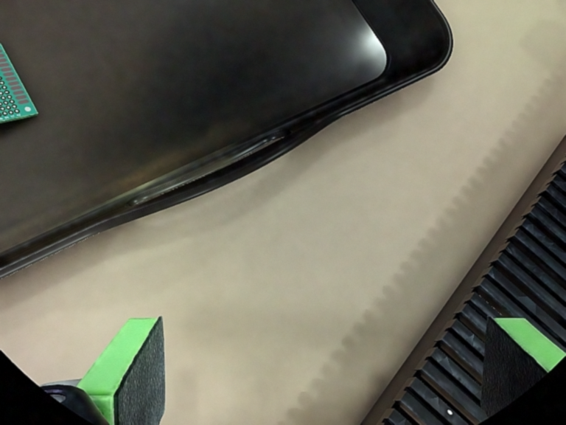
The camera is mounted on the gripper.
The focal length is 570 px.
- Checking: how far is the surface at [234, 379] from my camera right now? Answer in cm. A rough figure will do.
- 24 cm
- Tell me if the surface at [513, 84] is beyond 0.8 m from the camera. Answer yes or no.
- no
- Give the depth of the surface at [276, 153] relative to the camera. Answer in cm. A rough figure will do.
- 23 cm
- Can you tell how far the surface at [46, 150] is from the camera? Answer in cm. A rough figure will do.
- 25 cm
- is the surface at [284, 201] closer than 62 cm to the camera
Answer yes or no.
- yes
